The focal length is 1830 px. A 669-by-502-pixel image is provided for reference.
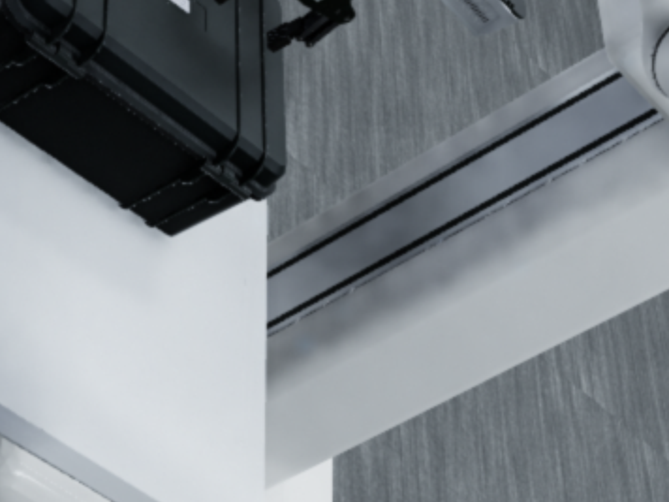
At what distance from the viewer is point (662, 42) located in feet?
4.45

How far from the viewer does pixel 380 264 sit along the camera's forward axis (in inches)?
76.18

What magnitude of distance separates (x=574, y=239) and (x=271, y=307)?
1.281 feet

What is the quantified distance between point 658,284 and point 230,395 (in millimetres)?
570

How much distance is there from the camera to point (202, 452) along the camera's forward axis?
54.62 inches

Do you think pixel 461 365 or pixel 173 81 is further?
pixel 461 365

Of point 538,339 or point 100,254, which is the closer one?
point 100,254

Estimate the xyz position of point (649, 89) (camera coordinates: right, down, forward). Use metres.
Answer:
(0.279, -0.143, 1.618)

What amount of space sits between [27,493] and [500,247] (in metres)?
0.55

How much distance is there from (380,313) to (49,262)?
61.2cm

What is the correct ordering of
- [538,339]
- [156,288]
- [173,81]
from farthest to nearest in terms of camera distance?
[538,339] > [156,288] > [173,81]

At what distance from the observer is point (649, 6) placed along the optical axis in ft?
4.40

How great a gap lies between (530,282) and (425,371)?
6.79 inches

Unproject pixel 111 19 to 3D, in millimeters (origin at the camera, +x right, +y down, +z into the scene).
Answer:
(-160, -166, 1312)

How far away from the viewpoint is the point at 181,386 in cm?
140.4

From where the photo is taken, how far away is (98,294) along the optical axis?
4.506 ft

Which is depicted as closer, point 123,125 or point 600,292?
point 123,125

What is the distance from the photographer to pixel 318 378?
1949 mm

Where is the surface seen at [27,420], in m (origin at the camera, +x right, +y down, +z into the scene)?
(-0.208, 0.115, 1.246)

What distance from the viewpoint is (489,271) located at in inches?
72.14

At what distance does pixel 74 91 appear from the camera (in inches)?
52.44

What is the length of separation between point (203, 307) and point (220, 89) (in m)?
0.19

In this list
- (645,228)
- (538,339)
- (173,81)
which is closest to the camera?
(173,81)
